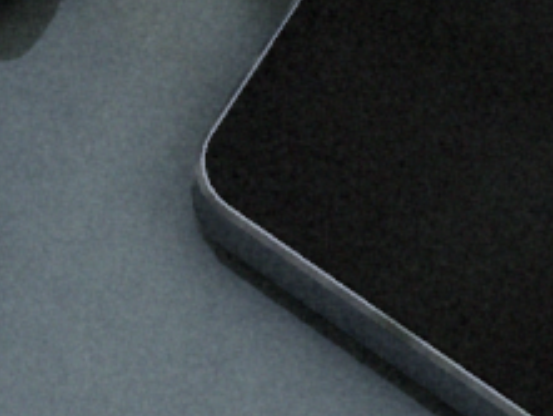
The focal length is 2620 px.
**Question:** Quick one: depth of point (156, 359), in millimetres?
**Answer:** Somewhere near 329 mm.

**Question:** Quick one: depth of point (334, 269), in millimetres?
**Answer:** Somewhere near 325 mm.

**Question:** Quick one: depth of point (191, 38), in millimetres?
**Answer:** Somewhere near 352 mm.

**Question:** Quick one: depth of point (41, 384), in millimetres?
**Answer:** Somewhere near 326 mm.

